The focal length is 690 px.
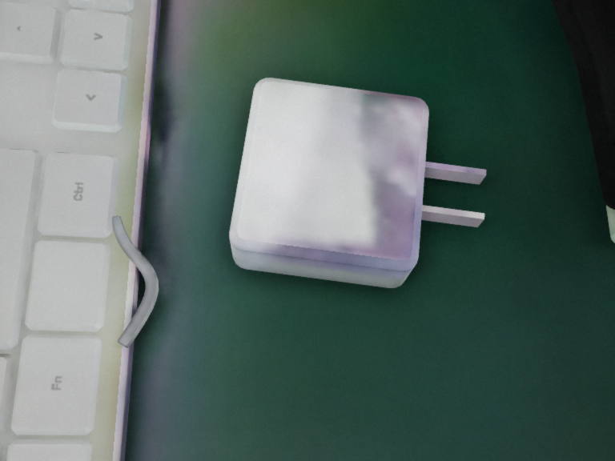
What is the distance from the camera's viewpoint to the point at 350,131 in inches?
6.81

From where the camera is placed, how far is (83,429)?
0.156m

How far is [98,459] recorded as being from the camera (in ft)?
0.510

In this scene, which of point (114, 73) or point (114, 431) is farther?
point (114, 73)

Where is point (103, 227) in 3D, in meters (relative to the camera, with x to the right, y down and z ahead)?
(-0.051, -0.001, 0.172)

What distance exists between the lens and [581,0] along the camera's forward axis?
0.498ft

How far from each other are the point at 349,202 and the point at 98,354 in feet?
0.228

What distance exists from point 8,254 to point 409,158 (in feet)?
0.327

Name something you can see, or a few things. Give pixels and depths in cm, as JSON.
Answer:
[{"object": "white block", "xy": [359, 210], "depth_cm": 16.6}]

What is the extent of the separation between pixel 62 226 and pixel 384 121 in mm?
84

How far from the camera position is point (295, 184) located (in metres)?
0.167

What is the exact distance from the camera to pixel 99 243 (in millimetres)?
170

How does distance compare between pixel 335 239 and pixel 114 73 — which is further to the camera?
pixel 114 73

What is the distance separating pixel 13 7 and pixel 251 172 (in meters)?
0.083

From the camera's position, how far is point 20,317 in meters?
0.163

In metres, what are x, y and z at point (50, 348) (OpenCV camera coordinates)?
(-0.059, 0.027, 0.160)

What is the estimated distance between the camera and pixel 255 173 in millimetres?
168
